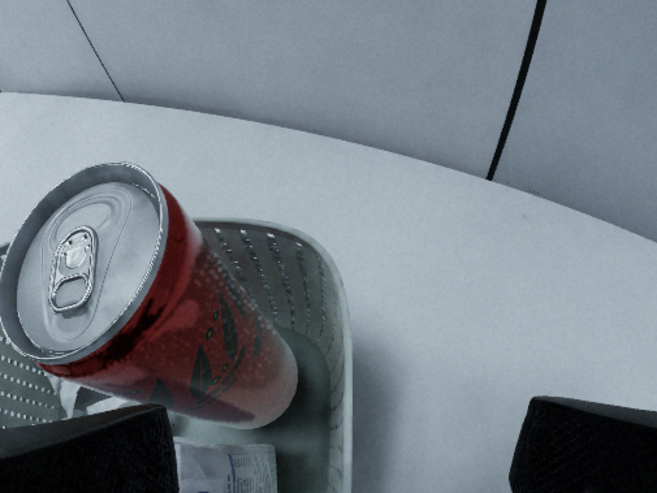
(1) Find the distance between the drink can at (x=77, y=306) and the surface at (x=276, y=77).
Solution: 241 millimeters
(2) Work out how far the drink can at (x=77, y=306) is from the camera's viewpoint.
Solution: 71 millimeters
(3) Which has the lower depth value, the surface at (x=177, y=422) or the surface at (x=276, y=77)?
Solution: the surface at (x=177, y=422)
(4) What's the distance from my viewpoint to the surface at (x=527, y=93)?
Solution: 187 millimeters
